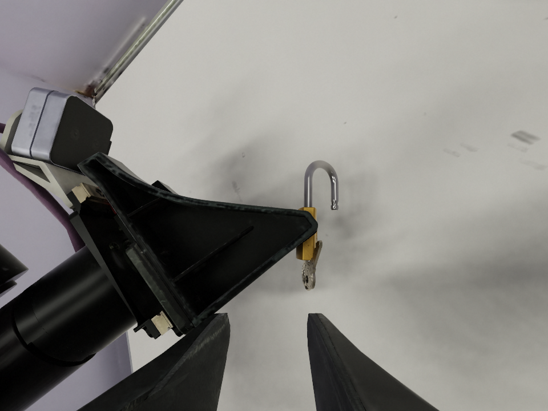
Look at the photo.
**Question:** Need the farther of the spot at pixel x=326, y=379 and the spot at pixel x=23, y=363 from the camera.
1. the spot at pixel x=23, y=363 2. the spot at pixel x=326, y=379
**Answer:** 1.

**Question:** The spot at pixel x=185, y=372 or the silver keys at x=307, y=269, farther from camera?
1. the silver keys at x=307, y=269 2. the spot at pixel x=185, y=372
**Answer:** 1.

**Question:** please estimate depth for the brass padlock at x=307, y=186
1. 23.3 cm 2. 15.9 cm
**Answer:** 2.

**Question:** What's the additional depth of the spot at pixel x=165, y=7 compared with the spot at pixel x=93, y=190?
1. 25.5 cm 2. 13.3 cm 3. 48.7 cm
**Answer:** 1.

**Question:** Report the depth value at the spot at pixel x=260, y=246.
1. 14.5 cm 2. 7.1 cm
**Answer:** 1.

